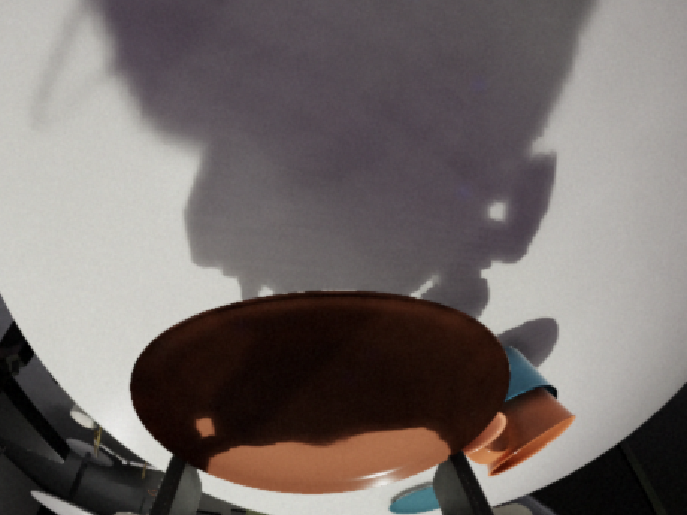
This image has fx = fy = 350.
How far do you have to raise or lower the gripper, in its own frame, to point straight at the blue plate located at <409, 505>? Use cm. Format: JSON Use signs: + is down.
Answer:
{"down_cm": 28.4}
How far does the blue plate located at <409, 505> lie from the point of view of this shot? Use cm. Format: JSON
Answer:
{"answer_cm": 28.7}
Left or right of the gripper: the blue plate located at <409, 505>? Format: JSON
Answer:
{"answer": "right"}
